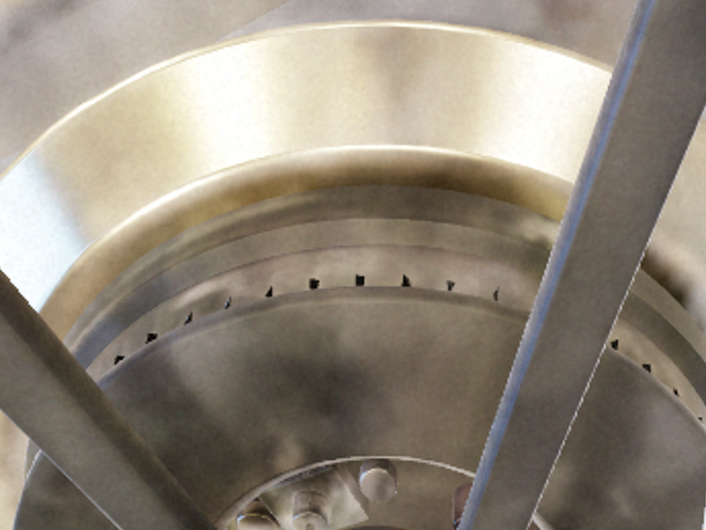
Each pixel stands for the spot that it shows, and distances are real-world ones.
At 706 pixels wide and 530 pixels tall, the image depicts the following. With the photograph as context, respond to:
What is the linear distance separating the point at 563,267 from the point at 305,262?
0.219 feet

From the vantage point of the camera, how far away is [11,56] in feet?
0.875

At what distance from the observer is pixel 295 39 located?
0.858 ft

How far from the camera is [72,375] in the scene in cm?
20.8

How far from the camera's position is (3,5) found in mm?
260

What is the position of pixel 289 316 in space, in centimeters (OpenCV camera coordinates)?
(-0.9, 0.7, 24.2)

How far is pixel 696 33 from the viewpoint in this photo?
0.579 ft

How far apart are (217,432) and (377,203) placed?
4.0 centimetres

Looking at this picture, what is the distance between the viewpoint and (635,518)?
25.8cm

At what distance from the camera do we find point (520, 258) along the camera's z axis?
0.255 m

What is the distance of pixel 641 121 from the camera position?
182 mm

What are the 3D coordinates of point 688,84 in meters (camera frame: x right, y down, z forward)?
(0.034, -0.018, 0.180)

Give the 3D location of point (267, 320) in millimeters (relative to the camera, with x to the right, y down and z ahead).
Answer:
(-12, 8, 243)

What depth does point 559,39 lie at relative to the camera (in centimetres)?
26.0
